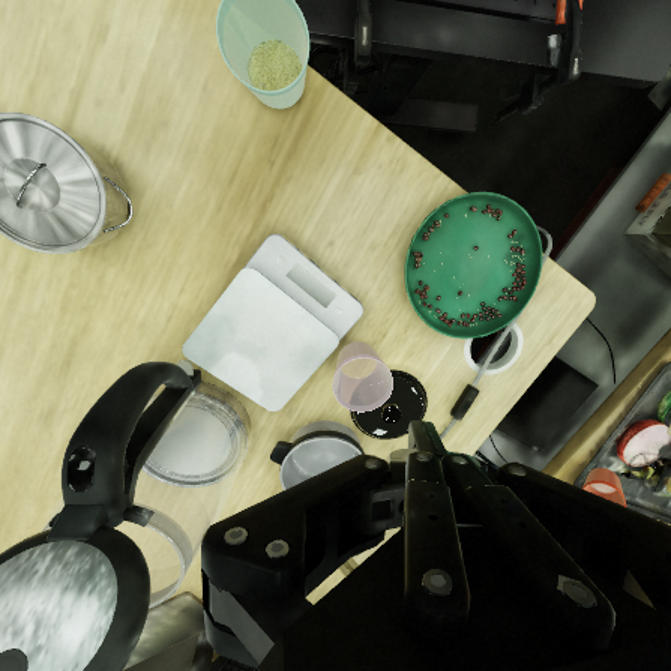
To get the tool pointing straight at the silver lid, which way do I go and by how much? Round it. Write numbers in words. left thirty-three centimetres / up sixteen centimetres
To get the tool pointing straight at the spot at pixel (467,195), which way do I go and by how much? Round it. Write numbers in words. right nine centimetres / up eighteen centimetres
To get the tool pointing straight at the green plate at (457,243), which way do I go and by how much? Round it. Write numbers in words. right nine centimetres / up thirteen centimetres
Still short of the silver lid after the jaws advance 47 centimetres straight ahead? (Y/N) N
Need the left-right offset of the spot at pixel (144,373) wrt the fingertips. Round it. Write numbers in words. left twenty-four centimetres
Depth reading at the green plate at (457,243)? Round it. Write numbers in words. forty-six centimetres
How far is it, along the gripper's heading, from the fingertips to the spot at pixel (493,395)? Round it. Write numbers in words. thirty-seven centimetres
